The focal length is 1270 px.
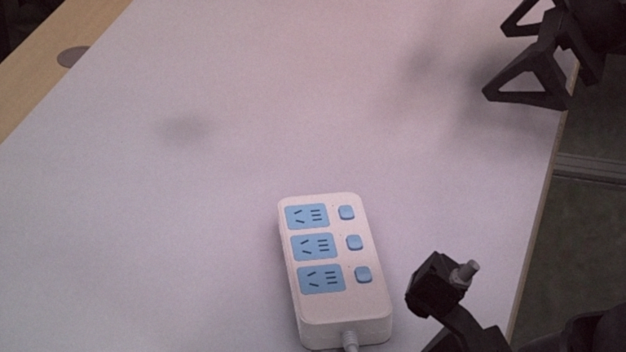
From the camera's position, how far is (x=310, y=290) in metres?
0.96

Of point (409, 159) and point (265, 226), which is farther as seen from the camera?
point (409, 159)

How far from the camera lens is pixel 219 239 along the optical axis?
1.07 m

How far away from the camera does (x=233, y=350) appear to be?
95.3 centimetres

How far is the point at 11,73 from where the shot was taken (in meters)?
1.35

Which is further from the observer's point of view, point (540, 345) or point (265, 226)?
point (265, 226)

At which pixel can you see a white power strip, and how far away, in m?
[326,244], 1.013 m

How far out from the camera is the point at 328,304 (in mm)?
951

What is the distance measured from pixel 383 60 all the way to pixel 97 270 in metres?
0.43

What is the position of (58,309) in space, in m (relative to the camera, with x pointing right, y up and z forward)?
(-0.199, -0.104, 0.996)

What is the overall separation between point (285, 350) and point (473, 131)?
35.2 centimetres

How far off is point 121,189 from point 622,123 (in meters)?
1.66

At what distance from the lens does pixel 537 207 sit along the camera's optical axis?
1101mm

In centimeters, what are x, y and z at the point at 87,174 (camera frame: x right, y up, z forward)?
(-20.4, 0.1, 115.4)

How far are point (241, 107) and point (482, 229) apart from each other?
296 mm

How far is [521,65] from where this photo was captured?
111.8 cm

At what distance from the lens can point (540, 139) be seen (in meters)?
1.19

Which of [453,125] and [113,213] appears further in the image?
[453,125]
